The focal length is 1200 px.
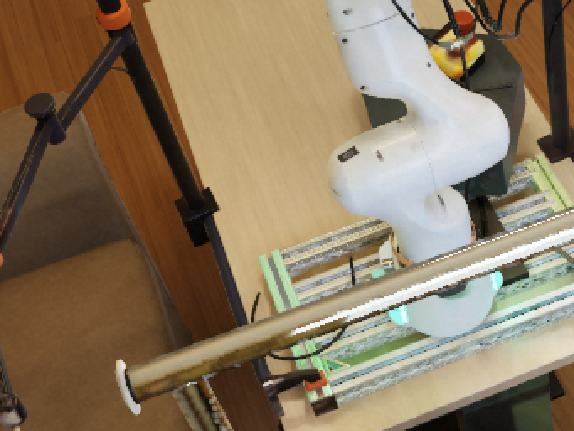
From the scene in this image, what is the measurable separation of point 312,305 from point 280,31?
66.64 inches

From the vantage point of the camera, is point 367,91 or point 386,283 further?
point 367,91

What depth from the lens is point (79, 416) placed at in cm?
226.5

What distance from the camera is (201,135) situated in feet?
7.552

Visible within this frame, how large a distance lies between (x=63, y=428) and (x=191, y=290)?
2.591 feet

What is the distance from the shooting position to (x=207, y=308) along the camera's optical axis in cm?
294.7

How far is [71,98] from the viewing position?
5.794 ft

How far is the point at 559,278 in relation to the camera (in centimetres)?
189.8

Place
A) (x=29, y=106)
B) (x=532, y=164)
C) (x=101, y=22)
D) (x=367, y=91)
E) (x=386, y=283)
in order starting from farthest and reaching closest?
1. (x=532, y=164)
2. (x=101, y=22)
3. (x=29, y=106)
4. (x=367, y=91)
5. (x=386, y=283)

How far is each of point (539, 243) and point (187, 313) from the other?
2193 millimetres

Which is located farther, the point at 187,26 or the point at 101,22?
the point at 187,26

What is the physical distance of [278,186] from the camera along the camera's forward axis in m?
2.170

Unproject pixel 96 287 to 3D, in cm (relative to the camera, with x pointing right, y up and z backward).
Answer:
(-38.5, -14.6, -247.4)

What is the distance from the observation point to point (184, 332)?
2824mm

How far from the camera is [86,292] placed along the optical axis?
2.469m

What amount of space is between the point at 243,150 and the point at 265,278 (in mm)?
313

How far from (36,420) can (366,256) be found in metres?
0.743

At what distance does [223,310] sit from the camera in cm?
293.3

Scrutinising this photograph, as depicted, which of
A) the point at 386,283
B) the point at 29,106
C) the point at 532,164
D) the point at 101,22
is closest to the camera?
the point at 386,283

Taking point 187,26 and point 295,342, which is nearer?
point 295,342

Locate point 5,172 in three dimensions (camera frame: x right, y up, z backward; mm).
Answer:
(-544, 83, -2381)

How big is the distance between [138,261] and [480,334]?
0.918 m

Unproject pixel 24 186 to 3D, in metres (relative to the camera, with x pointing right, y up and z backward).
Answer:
(-0.351, 0.039, -1.644)
